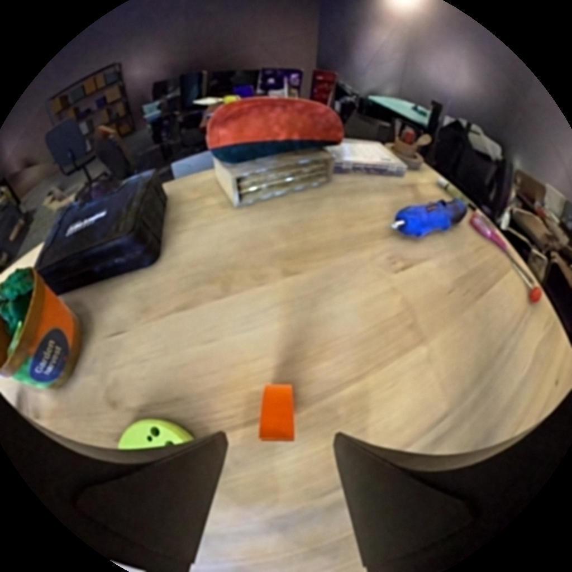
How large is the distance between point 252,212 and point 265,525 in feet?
1.260

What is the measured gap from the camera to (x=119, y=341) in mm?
206

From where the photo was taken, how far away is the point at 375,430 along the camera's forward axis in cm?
16.7

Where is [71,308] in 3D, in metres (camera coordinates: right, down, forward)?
(-0.317, 0.033, 0.223)

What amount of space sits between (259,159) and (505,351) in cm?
47.4

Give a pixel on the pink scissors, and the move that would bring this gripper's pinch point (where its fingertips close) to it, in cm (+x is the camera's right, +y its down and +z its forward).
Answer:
(488,230), offset (42.1, -19.1, 22.6)

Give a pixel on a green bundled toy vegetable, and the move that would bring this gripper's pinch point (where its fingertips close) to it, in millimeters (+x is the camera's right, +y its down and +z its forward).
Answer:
(31,285), offset (-291, -79, 42)

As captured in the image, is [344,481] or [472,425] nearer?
[344,481]

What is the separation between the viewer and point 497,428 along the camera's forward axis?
5.71 inches

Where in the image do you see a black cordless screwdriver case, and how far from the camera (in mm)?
(115,236), 211 mm

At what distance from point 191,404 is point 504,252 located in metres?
0.594

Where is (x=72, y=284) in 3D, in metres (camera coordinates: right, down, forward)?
(-0.316, -0.003, 0.226)

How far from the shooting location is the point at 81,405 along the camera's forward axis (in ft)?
0.512

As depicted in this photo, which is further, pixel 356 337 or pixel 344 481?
pixel 356 337

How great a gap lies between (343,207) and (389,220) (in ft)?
0.256

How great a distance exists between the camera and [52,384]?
0.144 m

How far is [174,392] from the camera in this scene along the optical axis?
182 millimetres

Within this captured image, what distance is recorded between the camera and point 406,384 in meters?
0.190

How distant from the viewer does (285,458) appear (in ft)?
0.507

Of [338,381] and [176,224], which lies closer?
[338,381]
